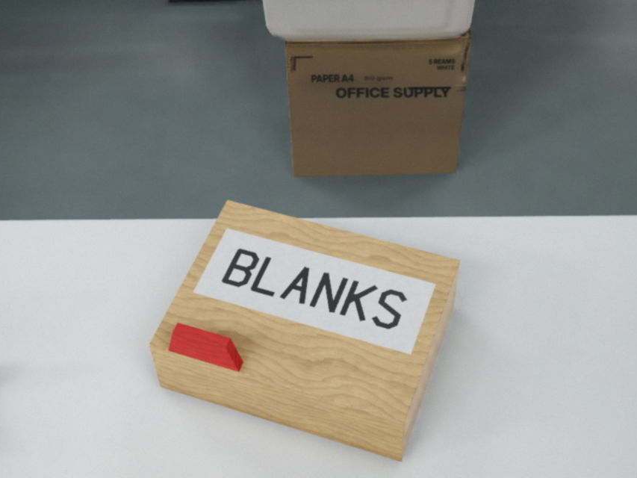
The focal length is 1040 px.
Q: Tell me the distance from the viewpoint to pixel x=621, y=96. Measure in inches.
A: 78.7
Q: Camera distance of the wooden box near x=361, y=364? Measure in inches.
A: 22.8
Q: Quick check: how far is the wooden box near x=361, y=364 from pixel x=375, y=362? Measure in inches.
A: 0.3
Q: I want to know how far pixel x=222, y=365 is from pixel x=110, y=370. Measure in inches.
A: 3.7
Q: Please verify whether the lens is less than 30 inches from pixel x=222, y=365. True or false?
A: True
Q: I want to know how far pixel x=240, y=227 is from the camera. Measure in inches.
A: 25.4
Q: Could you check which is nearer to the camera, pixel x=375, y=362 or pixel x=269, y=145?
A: pixel x=375, y=362
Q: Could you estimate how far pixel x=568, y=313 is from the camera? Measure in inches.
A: 25.8
